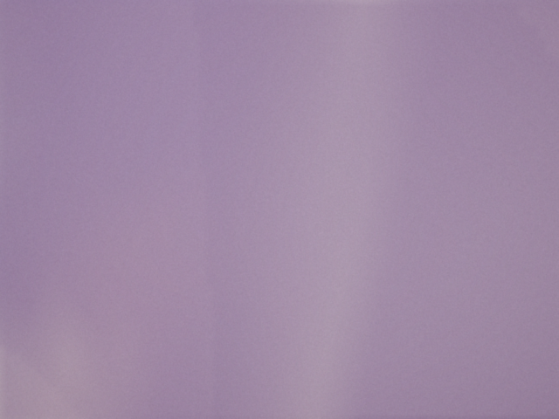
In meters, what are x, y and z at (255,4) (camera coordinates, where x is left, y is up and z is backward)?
(0.006, 0.049, -0.525)

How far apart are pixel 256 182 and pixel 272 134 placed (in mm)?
12

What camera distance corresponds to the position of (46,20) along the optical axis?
1.770 feet

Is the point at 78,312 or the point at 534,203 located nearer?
the point at 534,203

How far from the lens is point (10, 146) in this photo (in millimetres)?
546

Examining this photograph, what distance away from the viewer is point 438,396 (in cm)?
52.4

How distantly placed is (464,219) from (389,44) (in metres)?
0.045

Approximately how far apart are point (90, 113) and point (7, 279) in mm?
48

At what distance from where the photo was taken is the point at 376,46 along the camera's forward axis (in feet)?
1.699

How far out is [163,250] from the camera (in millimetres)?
538

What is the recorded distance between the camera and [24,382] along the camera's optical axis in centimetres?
55.2

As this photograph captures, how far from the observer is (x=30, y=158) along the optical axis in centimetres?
54.5

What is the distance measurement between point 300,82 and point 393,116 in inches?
0.94

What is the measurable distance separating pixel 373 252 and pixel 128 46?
0.078 meters

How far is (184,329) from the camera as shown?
1.769ft

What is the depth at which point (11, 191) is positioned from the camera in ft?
1.796

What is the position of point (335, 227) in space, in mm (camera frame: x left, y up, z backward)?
(-13, -4, -526)

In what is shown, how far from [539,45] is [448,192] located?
0.040 m

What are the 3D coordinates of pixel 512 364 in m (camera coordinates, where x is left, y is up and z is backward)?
(-0.055, -0.036, -0.518)
